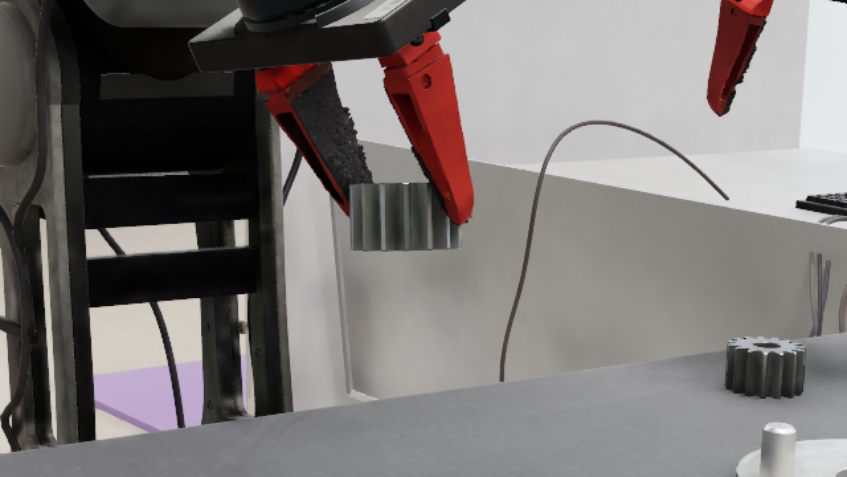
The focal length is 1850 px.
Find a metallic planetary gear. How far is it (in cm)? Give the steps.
Pixel: (387, 221)
Edge pixels: (349, 217), (448, 217)
Span in the image = 448 - 349 = 99 px
Actual span: about 3.8 cm
Depth = focal length * actual span / span in the image = 1850 * 3.8 / 99 = 71.0 cm
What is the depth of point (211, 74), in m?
1.205
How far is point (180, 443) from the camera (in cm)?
86.5
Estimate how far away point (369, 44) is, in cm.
63.0
